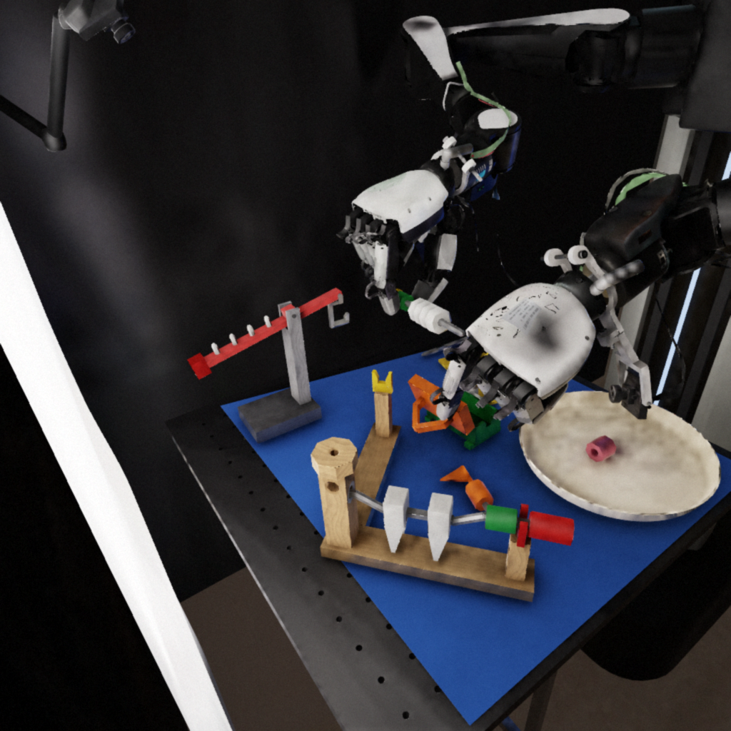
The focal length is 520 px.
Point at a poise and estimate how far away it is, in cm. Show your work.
Location: (600, 444)
Edge pixels: (588, 456), (613, 441)
Size in the image = √((613 - 588)² + (456 - 441)²) = 29 px
Actual size ≈ 3.0 cm
Depth = focal length × actual size / size in the image = 520 × 3.0 / 29 = 53.8 cm
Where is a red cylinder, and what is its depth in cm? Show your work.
Location: (558, 535)
Edge pixels: (529, 524), (573, 532)
Size in the image = √((573 - 529)² + (532 - 524)²) = 45 px
Actual size ≈ 3.2 cm
Depth = focal length × actual size / size in the image = 520 × 3.2 / 45 = 37.0 cm
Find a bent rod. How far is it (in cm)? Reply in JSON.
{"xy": [505, 525], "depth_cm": 40.6}
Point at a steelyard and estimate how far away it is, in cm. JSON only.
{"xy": [288, 402], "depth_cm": 66.4}
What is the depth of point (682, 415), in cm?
94.0
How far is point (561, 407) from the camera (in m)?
0.638
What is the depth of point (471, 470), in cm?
57.2
